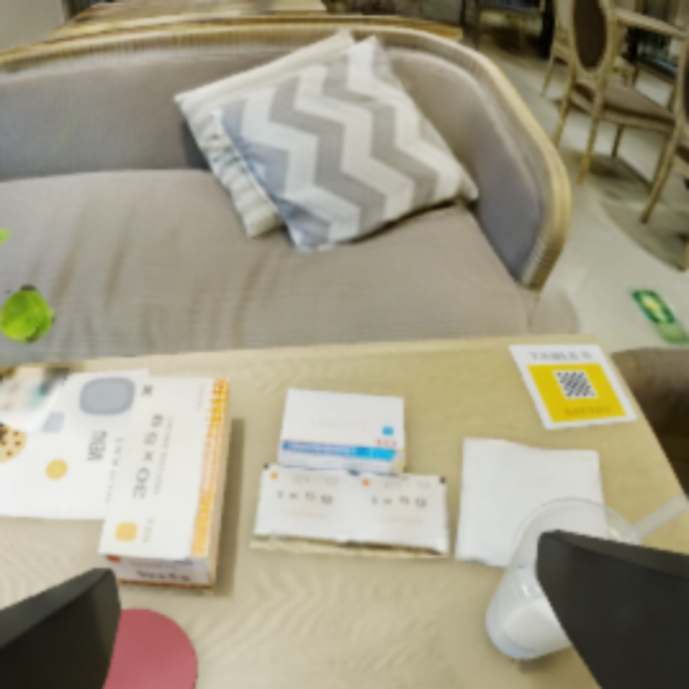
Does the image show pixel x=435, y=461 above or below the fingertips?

Above.

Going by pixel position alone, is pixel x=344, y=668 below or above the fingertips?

Below.

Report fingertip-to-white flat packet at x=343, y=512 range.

32.6 centimeters.

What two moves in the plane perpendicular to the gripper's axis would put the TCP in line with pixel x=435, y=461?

13.1 centimeters to the right; 7.5 centimeters down.

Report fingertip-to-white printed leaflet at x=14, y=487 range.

41.7 centimeters.

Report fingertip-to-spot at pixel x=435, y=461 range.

37.8 centimeters.

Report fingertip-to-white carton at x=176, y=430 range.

32.9 centimeters.

